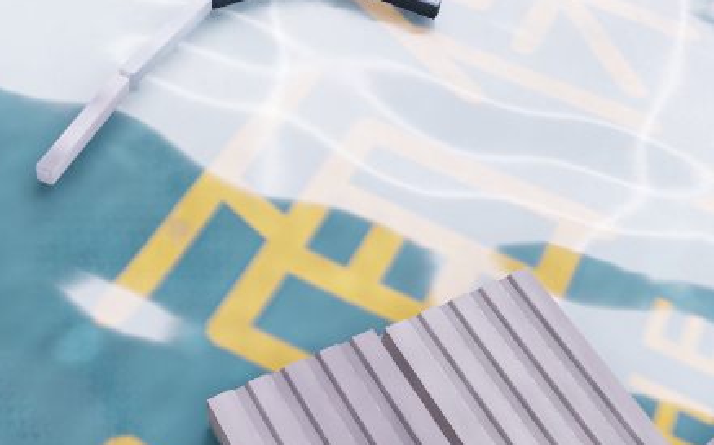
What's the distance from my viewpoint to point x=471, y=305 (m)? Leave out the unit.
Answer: 0.291
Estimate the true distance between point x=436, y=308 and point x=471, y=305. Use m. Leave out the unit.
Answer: 0.010
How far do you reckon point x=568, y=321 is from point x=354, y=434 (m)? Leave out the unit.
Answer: 0.067
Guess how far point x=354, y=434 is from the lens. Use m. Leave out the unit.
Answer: 0.263
